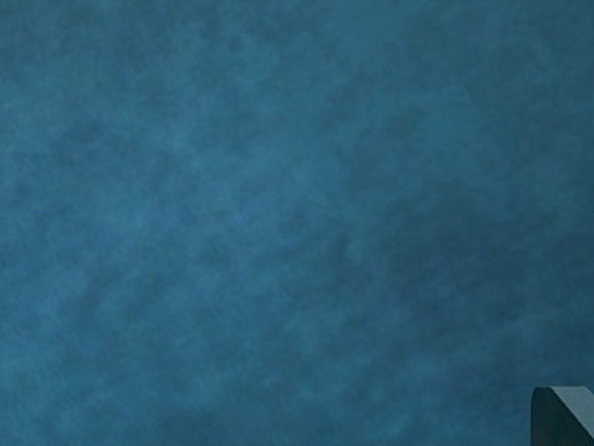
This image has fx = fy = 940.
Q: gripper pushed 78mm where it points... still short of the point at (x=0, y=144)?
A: Yes
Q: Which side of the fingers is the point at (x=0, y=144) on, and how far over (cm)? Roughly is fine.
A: left by 7
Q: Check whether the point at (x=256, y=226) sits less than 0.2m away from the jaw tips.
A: Yes
